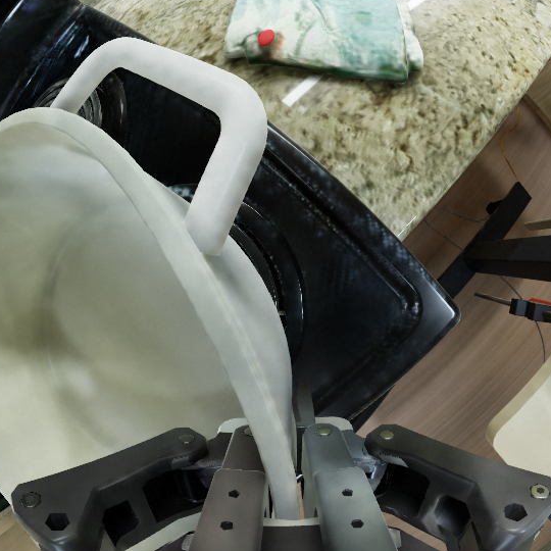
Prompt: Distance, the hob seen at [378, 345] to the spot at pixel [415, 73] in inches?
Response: 10.0 in

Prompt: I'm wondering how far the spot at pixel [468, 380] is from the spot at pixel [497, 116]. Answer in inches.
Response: 46.8 in

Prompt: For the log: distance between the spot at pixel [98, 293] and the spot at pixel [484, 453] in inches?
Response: 66.3 in

